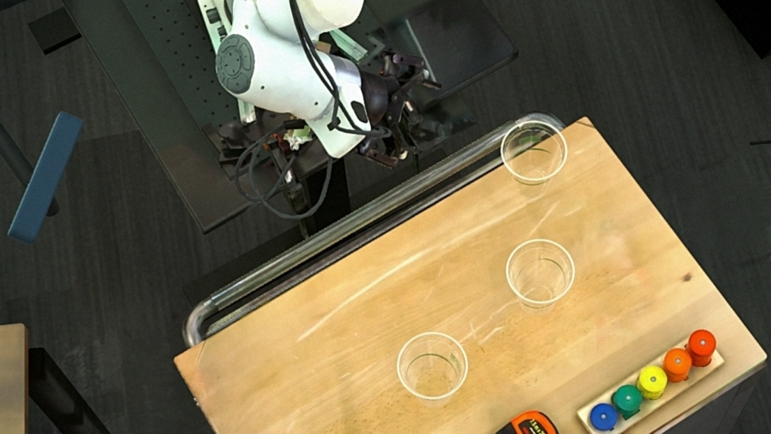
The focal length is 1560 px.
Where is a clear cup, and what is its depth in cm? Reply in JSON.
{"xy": [535, 157], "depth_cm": 229.9}
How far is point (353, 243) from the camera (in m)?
2.346
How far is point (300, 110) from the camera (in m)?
1.928
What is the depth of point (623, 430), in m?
2.148
